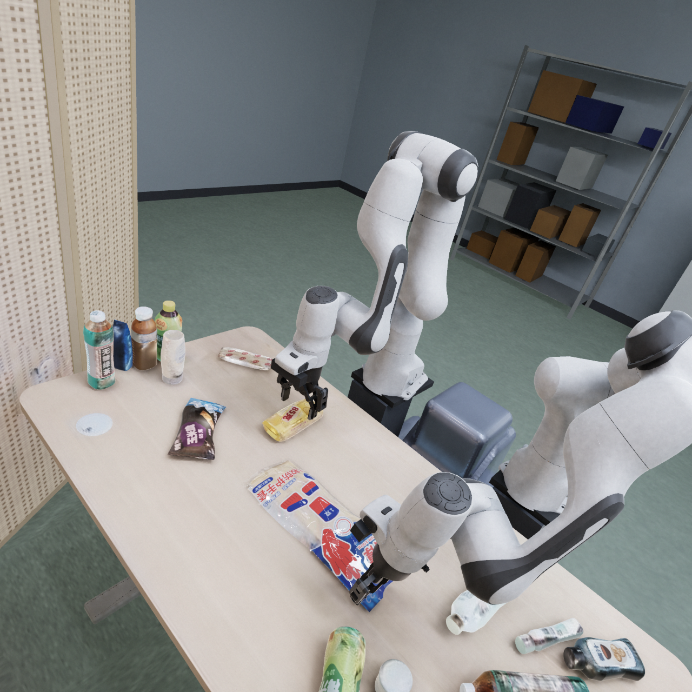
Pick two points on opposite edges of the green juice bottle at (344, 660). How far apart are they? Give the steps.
Actual span ≈ 6.4 cm
Edge pixels: (324, 657), (364, 664)
Apparent span = √((364 − 324)² + (664 − 657)²) = 41 px
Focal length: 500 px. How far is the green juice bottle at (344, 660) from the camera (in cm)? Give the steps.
Depth = focal length × actual span ÷ apparent span = 500 × 6.4 ÷ 41 = 78.0 cm
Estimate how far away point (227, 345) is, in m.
1.510
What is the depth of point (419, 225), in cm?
120.6
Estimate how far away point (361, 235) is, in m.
1.082
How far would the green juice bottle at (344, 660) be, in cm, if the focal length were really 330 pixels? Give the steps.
Depth = focal length × actual span ÷ apparent span = 330 × 6.4 ÷ 41 = 51.5 cm
